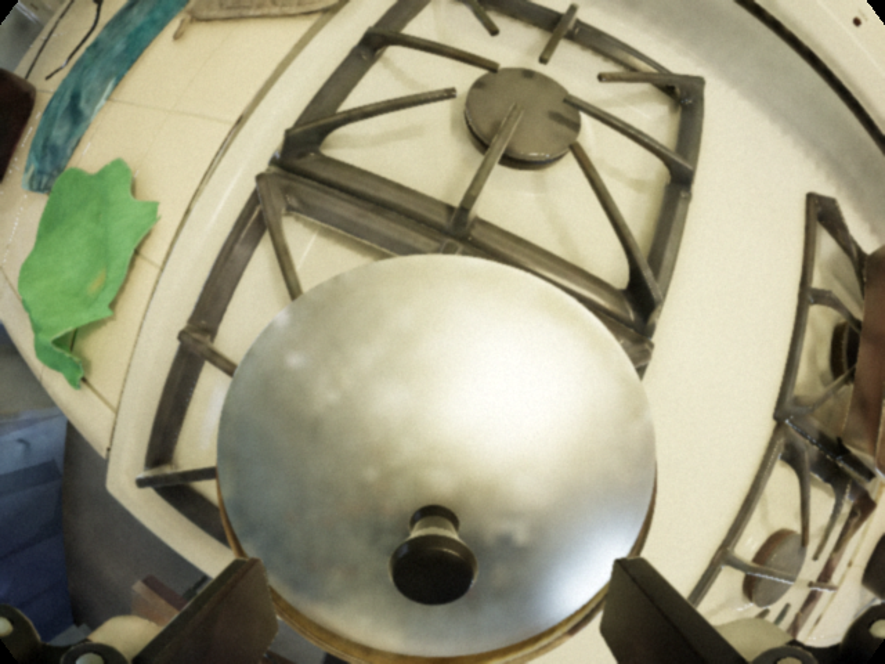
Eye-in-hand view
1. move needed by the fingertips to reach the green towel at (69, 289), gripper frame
262 millimeters to the left, 92 millimeters up and 93 millimeters forward.
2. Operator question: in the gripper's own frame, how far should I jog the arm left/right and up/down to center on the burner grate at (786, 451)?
The sideways and vertical offset from the gripper's axis to the burner grate at (786, 451) is 264 millimeters to the right and 29 millimeters down.
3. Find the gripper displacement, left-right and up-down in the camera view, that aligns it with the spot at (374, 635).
Needs 25 millimeters to the left and 54 millimeters down to point at the spot at (374, 635).
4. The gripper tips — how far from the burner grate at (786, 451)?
Around 291 millimeters to the burner grate at (786, 451).
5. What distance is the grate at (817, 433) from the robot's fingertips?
Something like 343 millimeters.
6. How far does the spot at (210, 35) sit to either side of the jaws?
204 millimeters to the left to line up with the spot at (210, 35).
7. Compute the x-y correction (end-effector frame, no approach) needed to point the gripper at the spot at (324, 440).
I'd say 33 millimeters to the left and 29 millimeters up.
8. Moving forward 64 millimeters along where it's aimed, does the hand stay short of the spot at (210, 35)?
Yes.
